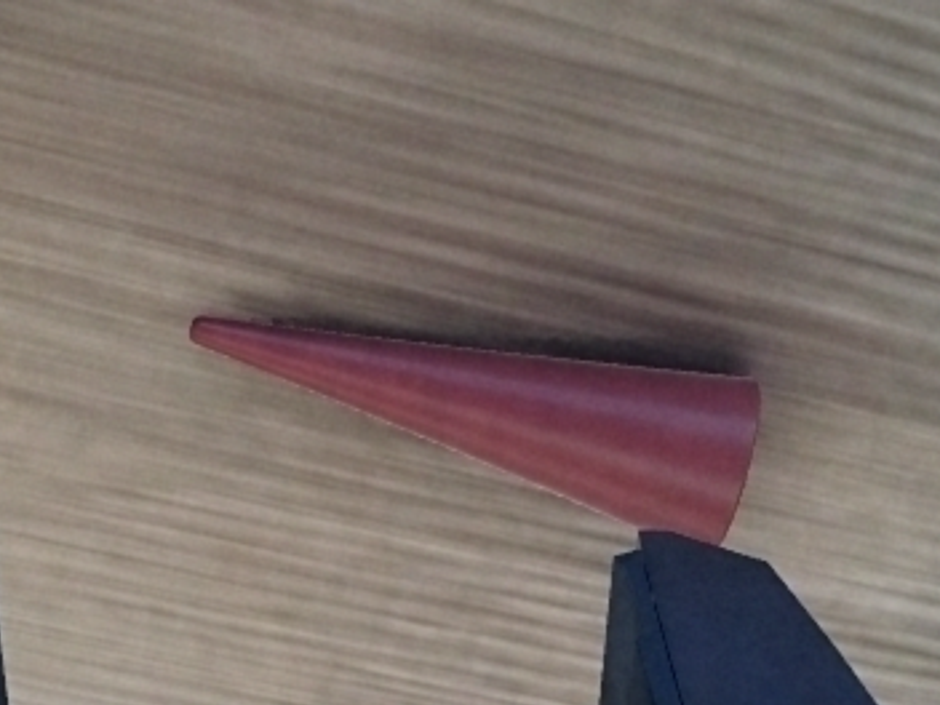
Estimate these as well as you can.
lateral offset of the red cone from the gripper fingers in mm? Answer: 45 to the right
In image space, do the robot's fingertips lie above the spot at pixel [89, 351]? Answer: no
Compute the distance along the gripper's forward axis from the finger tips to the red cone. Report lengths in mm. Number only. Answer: 82
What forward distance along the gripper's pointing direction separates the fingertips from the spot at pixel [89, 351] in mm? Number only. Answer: 105
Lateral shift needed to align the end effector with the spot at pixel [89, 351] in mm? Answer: 32 to the left
